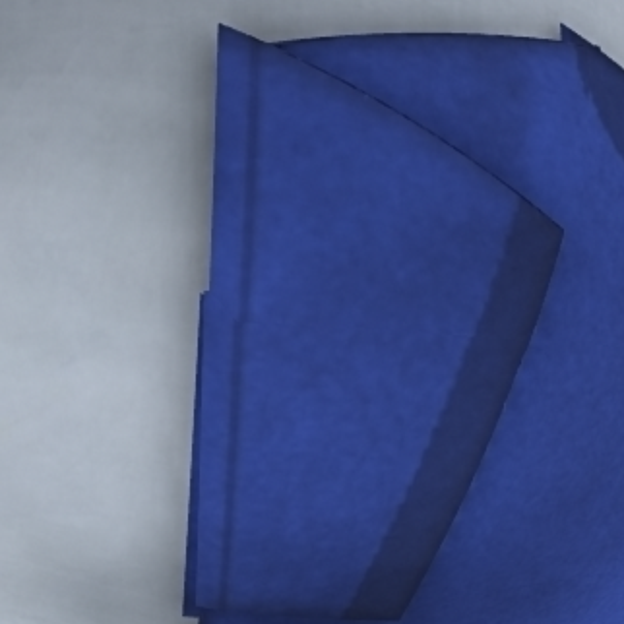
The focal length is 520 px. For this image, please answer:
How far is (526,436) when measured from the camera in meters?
0.115

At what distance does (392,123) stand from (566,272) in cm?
5.1

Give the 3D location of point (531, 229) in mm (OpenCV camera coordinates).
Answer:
(44, -17, 98)

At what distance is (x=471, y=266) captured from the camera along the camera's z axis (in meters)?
0.097

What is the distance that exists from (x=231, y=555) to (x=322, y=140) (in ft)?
0.275

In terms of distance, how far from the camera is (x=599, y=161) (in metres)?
0.104

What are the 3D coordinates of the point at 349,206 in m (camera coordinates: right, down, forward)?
(0.007, -0.018, 0.090)

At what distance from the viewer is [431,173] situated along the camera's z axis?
0.302 feet

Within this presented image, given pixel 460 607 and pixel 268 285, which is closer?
pixel 268 285

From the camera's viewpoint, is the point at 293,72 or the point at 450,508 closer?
the point at 293,72

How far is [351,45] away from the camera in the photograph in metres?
0.088

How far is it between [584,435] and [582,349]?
0.023 m

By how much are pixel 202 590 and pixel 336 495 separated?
1.51 inches

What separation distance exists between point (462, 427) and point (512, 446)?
20 mm

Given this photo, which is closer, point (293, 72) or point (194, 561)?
point (293, 72)

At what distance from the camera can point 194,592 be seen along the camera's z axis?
0.107m

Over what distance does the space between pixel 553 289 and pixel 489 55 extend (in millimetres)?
50

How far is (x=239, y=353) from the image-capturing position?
92mm

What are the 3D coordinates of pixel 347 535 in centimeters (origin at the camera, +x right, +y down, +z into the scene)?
(0.9, 4.7, 10.5)

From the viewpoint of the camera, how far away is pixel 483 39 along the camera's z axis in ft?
0.304

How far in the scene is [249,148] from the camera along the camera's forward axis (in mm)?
85
